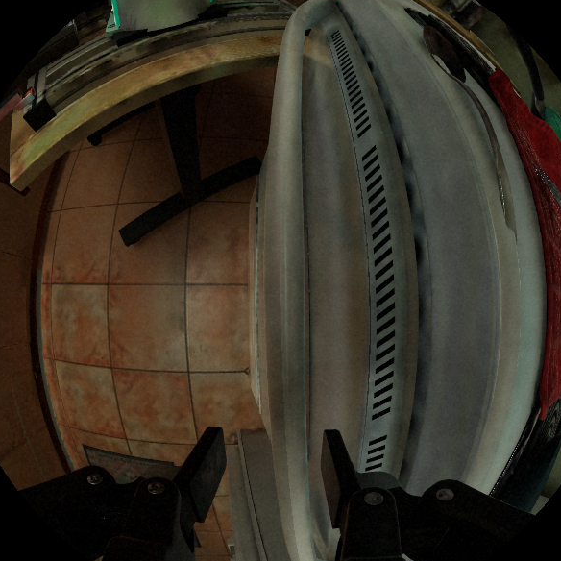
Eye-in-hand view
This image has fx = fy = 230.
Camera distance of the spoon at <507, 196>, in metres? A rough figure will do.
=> 0.05
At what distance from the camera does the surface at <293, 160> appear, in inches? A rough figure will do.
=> 4
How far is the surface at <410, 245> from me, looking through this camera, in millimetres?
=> 122
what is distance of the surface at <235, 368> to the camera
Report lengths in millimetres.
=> 898
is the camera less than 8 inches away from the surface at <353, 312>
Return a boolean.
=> True
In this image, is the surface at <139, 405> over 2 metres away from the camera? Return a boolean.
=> False
